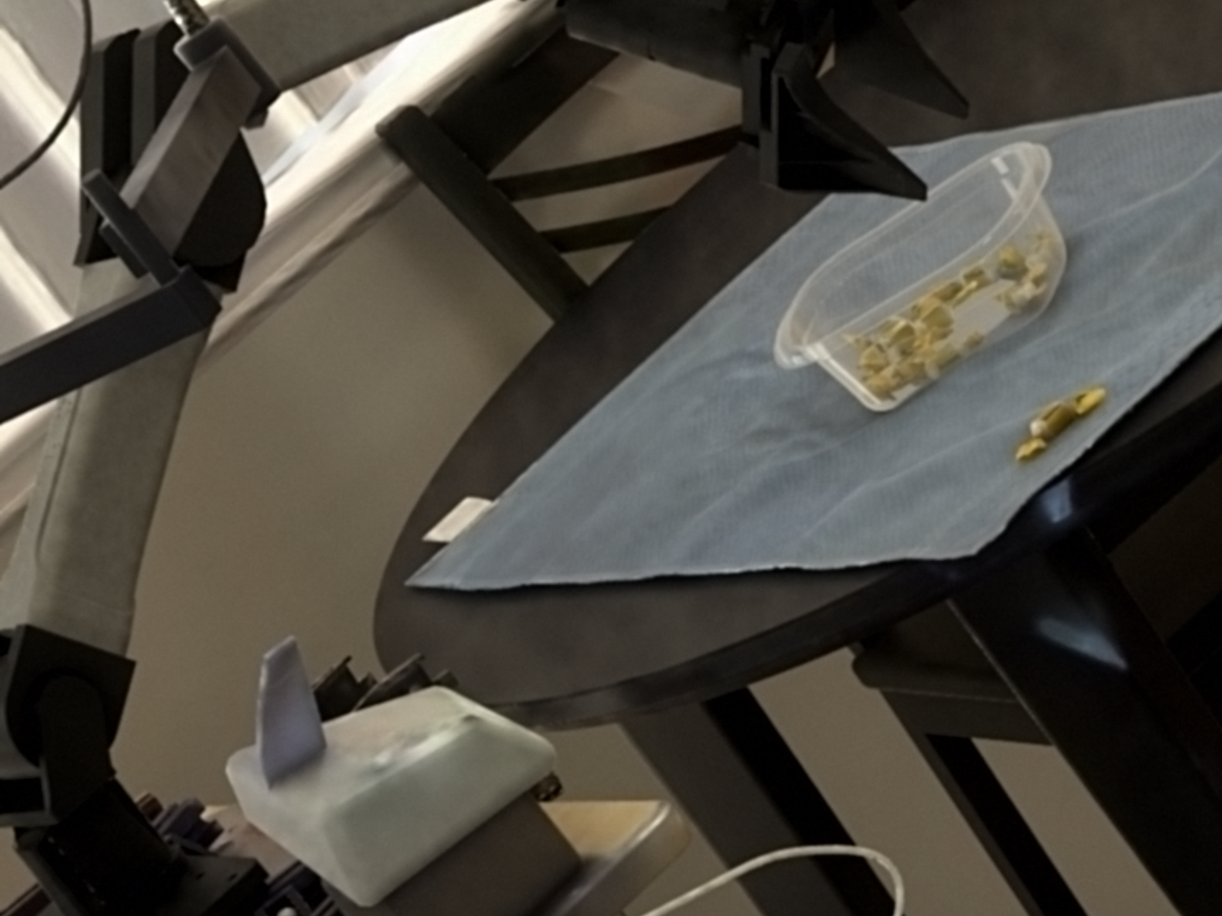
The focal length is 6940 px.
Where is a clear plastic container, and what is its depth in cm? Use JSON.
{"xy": [1008, 272], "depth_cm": 362.9}
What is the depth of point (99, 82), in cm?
350.3
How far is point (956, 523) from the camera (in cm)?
343.7
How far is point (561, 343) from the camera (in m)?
4.23
